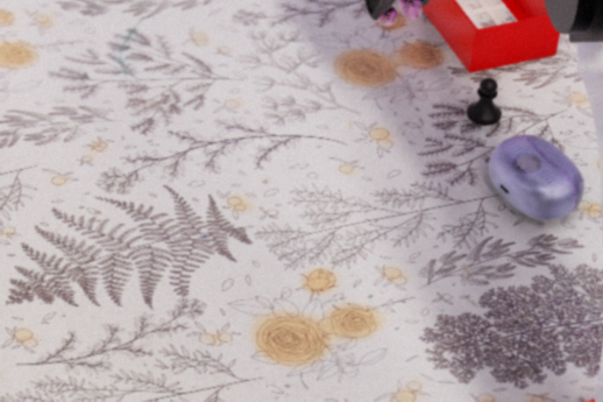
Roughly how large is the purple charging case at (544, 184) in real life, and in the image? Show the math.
Physical size ≈ 6.3 cm
Endpoints: (497, 144), (573, 209)
Size in pixels = √((573 − 497)² + (209 − 144)²) = 100 px
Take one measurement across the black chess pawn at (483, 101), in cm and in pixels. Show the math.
Physical size ≈ 3.1 cm
Endpoints: (483, 78), (483, 125)
Size in pixels = 125 − 78 = 47 px
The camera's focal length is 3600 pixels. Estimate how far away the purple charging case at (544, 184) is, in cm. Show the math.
Depth = focal length × physical size ÷ size in pixels = 3600 × 6.3 ÷ 100 = 226.8 cm
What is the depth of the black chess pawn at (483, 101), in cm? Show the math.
Depth = focal length × physical size ÷ size in pixels = 3600 × 3.1 ÷ 47 = 237.4 cm
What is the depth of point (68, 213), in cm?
215.3
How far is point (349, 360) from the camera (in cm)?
208.3
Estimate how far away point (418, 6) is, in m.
2.234
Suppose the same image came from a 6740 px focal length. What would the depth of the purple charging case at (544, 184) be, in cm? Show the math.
Depth = focal length × physical size ÷ size in pixels = 6740 × 6.3 ÷ 100 = 424.6 cm
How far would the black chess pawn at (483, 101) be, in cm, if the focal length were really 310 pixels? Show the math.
Depth = focal length × physical size ÷ size in pixels = 310 × 3.1 ÷ 47 = 20.4 cm
